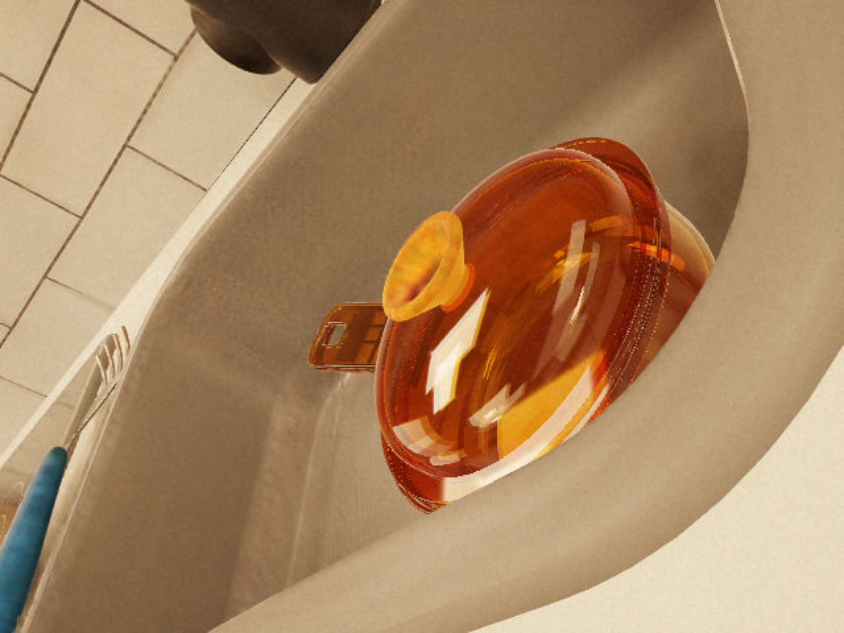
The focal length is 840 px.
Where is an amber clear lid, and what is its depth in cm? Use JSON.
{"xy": [547, 280], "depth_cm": 15.1}
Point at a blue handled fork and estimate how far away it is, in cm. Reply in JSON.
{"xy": [38, 514], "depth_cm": 26.4}
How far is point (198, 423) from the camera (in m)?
0.287
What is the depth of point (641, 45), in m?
0.213
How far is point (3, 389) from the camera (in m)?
0.468
